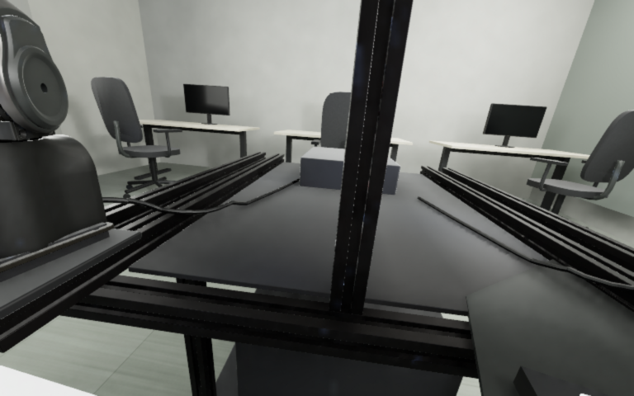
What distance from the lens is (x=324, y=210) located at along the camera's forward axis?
0.431m

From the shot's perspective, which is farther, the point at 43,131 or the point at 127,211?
the point at 127,211

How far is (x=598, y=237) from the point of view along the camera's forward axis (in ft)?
1.137

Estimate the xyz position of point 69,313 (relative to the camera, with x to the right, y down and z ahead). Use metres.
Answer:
(-0.230, 0.107, 0.221)

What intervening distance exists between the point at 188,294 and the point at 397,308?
420mm

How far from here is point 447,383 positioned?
0.401 meters

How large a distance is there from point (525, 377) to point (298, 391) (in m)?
0.425

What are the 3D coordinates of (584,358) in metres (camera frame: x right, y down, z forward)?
(0.199, 0.119, 0.177)

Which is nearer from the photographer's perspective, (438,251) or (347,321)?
(347,321)

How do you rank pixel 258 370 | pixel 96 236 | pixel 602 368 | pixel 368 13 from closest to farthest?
pixel 368 13 → pixel 602 368 → pixel 96 236 → pixel 258 370

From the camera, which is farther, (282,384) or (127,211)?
(282,384)

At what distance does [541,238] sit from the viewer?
0.337m

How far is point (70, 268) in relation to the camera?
0.186m

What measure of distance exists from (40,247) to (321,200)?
37.8 centimetres

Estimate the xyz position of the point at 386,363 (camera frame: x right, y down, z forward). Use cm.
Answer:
(5.9, 13.9, 19.9)

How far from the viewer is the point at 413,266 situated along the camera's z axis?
0.280 m

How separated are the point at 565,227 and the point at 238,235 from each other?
0.505 metres

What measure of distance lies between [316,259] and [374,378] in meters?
0.296

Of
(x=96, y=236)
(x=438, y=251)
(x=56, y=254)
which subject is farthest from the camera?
(x=438, y=251)

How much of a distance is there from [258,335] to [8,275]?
186 mm

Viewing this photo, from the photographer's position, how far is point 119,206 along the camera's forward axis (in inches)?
13.14

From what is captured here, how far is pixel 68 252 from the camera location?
203mm

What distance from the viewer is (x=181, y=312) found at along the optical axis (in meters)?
0.206
